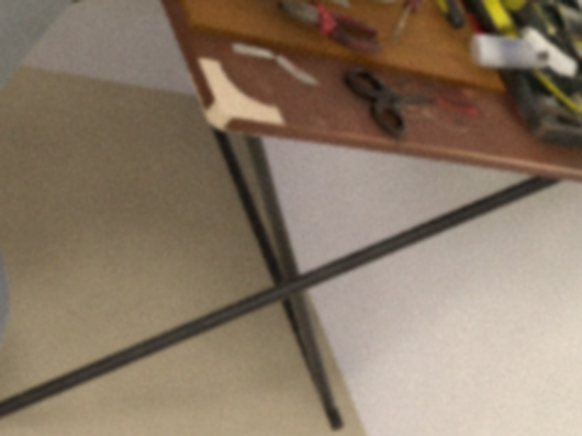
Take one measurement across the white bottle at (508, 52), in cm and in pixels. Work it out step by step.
Actual size ≈ 8.7 cm
Opposite edges: (470, 48), (535, 55)
Apparent size = √((535 - 470)² + (55 - 48)²) = 65 px
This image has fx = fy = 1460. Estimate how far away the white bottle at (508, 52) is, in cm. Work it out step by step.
Depth = focal length × actual size / apparent size = 1460 × 8.7 / 65 = 195.4 cm
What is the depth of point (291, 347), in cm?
251.9
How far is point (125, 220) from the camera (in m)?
2.44
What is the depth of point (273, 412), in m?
2.40
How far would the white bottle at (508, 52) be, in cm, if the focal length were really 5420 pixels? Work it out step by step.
Depth = focal length × actual size / apparent size = 5420 × 8.7 / 65 = 725.4 cm
